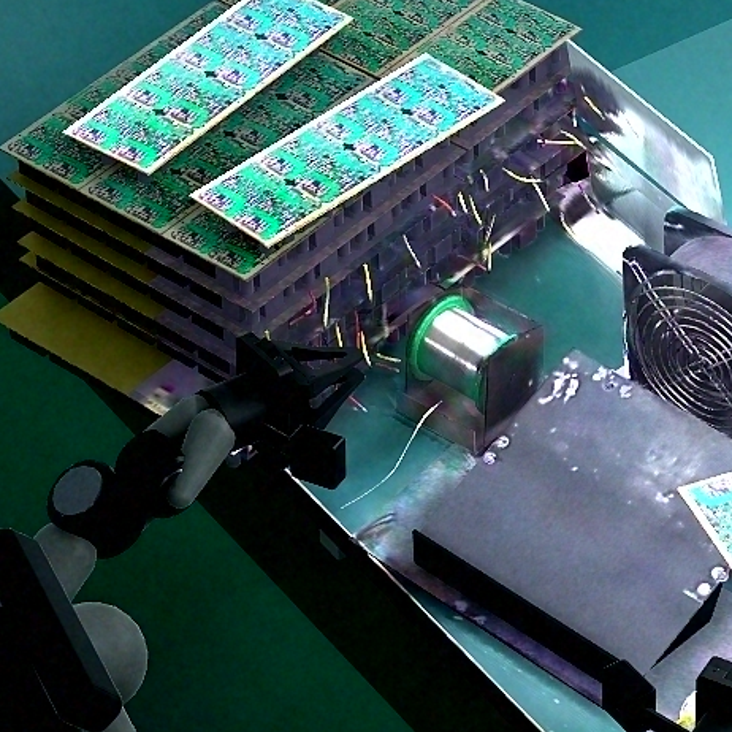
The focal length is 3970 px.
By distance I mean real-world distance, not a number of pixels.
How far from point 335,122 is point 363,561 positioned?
0.400 m

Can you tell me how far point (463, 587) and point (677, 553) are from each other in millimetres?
192

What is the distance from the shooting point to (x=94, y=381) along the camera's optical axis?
11.887ft

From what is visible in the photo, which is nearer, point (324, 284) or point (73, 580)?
point (73, 580)

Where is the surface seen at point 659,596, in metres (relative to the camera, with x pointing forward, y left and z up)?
(3.312, -0.244, -0.192)

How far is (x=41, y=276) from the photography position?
369.2cm

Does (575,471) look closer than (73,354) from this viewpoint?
Yes

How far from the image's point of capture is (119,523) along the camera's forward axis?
3.177m

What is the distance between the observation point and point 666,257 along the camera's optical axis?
333.3 cm

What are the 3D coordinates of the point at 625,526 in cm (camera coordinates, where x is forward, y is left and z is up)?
(335.6, -21.8, -13.5)

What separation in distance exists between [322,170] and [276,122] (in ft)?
0.386

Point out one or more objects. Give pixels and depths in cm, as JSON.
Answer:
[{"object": "spool holder", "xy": [487, 349], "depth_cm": 351.8}, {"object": "grey fan", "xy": [707, 322], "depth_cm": 334.1}]

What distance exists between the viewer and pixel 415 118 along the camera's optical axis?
3.564 metres

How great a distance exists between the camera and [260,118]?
3616 mm

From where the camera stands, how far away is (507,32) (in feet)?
12.148

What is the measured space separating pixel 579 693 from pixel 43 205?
700 mm

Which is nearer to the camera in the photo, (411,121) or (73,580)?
(73,580)

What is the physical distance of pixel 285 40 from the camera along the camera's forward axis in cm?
365.9
